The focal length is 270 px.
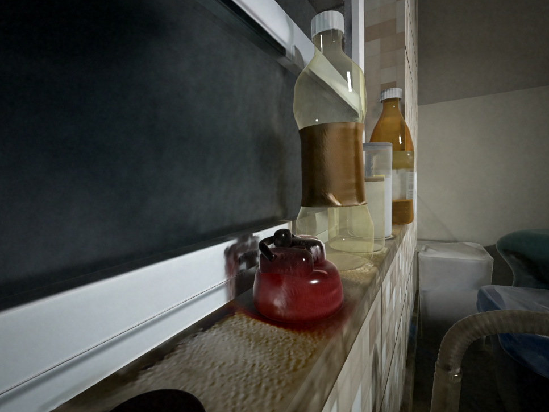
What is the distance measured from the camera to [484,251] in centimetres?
76.5

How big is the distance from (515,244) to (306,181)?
71.2cm

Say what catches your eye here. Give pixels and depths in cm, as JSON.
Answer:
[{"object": "flexible gooseneck tap", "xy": [450, 362], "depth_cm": 18.8}, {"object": "small red container", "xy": [294, 276], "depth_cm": 14.8}, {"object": "clear yellowish bottle", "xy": [334, 119], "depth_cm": 22.1}]

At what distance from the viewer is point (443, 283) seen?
740 millimetres

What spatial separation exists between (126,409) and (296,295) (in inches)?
3.40

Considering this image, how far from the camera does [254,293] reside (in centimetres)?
16.3

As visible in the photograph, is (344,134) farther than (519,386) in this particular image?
No

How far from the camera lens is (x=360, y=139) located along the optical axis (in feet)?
0.766

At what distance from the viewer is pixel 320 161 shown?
0.229 metres

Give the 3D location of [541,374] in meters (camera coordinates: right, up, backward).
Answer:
(0.388, -0.243, -0.398)

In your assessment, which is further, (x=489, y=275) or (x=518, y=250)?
(x=489, y=275)

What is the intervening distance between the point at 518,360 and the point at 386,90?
0.465 meters

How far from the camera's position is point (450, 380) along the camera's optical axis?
18.8 cm

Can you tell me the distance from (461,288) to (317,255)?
0.747m

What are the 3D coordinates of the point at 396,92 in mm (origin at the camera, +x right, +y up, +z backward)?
(201, 185, -448)

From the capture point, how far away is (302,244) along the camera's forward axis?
174 millimetres

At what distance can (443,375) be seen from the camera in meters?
0.191

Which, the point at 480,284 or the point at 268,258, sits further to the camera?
the point at 480,284
